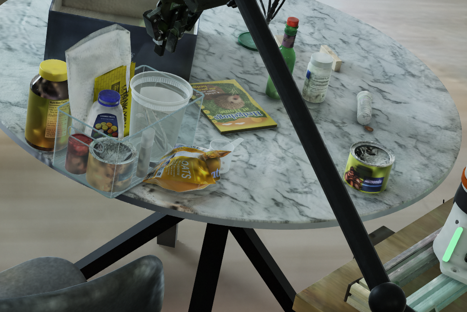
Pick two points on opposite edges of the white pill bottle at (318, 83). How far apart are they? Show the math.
Actual size ~ 5.1 cm
Opposite edges: (304, 80), (328, 86)
Size in the image = sqrt((328 - 304)**2 + (86 - 80)**2) = 25 px
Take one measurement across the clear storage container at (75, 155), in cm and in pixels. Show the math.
Actual size ~ 27.4 cm
Opposite edges: (53, 153), (194, 139)
Size in the image = sqrt((194 - 53)**2 + (153 - 139)**2) = 142 px
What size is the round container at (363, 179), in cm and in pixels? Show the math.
Actual size ~ 8.3 cm
Opposite edges: (347, 161), (390, 172)
Size in the image = sqrt((390 - 347)**2 + (172 - 161)**2) = 44 px
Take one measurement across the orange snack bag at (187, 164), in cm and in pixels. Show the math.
Actual size ~ 8.4 cm
Opposite edges: (183, 191), (190, 146)
Size in the image = sqrt((190 - 183)**2 + (191 - 146)**2) = 46 px
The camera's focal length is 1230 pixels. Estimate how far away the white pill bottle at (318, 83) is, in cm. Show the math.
Distance = focal length * actual size / size in the image = 1230 * 5.1 / 25 = 250.9 cm
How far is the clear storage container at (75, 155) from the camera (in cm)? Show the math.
Distance = focal length * actual size / size in the image = 1230 * 27.4 / 142 = 237.3 cm
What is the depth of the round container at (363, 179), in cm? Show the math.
Distance = focal length * actual size / size in the image = 1230 * 8.3 / 44 = 232.0 cm
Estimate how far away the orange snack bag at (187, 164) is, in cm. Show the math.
Distance = focal length * actual size / size in the image = 1230 * 8.4 / 46 = 224.6 cm
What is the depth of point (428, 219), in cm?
232.9
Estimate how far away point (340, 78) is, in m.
2.70
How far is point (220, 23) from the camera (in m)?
2.83
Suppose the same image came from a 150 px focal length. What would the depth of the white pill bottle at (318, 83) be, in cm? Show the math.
Distance = focal length * actual size / size in the image = 150 * 5.1 / 25 = 30.6 cm
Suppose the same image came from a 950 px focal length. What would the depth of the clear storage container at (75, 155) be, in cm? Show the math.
Distance = focal length * actual size / size in the image = 950 * 27.4 / 142 = 183.3 cm
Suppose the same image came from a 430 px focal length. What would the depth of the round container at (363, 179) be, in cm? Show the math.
Distance = focal length * actual size / size in the image = 430 * 8.3 / 44 = 81.1 cm
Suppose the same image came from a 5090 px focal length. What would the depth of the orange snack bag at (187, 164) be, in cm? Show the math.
Distance = focal length * actual size / size in the image = 5090 * 8.4 / 46 = 929.5 cm
